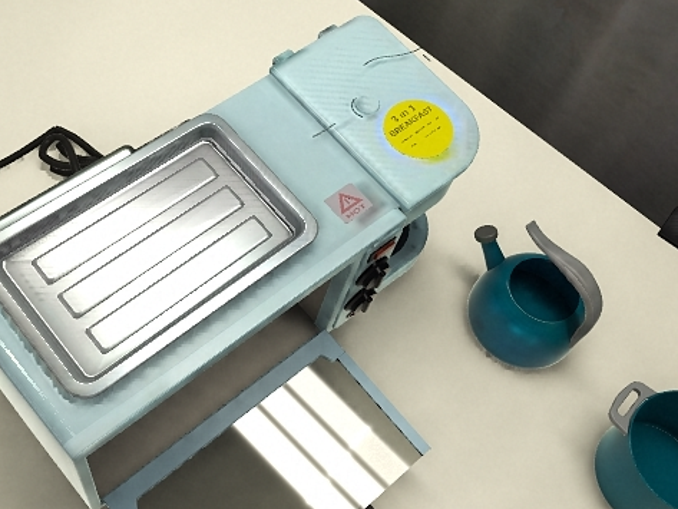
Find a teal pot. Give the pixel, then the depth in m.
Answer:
(657,448), 0.831 m

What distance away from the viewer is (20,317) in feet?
1.876

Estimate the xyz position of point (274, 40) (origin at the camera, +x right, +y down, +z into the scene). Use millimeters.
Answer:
(-78, -259, 1010)

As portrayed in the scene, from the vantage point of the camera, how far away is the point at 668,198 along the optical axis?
119.4 centimetres

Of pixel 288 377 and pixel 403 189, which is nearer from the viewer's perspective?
pixel 403 189

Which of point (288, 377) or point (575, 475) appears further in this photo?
point (575, 475)

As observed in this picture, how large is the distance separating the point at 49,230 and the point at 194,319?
0.134 metres

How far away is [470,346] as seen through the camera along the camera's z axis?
0.854m

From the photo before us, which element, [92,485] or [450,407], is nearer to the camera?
[92,485]

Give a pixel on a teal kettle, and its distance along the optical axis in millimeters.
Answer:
(513, 307), 807 millimeters

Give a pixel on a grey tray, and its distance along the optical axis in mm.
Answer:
(99, 240), 623 mm

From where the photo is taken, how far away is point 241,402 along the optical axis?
73.3 cm

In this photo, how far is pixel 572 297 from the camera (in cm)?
88.0

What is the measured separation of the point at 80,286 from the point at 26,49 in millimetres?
463

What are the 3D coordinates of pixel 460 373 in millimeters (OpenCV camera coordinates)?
(120, 118, 837)

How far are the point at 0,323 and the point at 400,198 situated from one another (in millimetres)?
318

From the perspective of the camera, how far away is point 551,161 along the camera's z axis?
98.6 centimetres

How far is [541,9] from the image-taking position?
1173mm

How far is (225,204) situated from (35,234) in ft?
0.477

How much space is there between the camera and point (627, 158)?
47.39 inches
